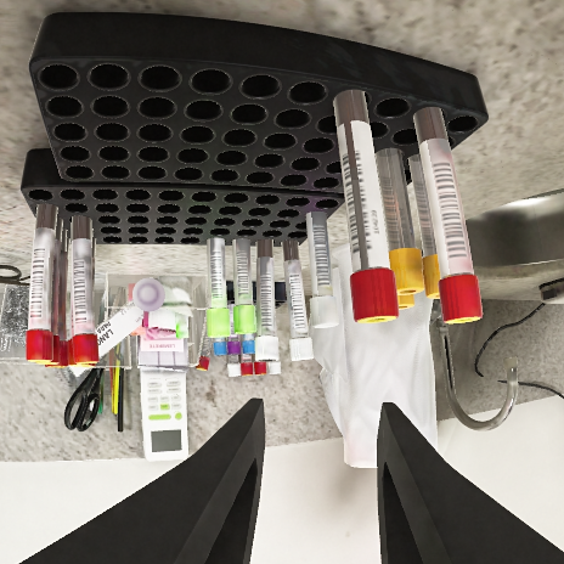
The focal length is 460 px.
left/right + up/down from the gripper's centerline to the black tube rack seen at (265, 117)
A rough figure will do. left: 3cm / up: 6cm
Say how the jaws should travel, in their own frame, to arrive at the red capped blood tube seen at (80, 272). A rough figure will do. left: 14cm / down: 2cm / forward: 13cm
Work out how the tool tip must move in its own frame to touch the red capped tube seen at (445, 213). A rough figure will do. right: 4cm / up: 3cm / forward: 8cm
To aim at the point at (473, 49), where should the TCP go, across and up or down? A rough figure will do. right: 6cm / up: 9cm
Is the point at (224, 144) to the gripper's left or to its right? left
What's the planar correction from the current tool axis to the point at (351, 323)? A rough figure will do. right: 2cm / down: 13cm
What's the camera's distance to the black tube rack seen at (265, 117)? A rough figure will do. 17cm
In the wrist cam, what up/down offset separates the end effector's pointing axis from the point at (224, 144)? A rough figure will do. up: 5cm
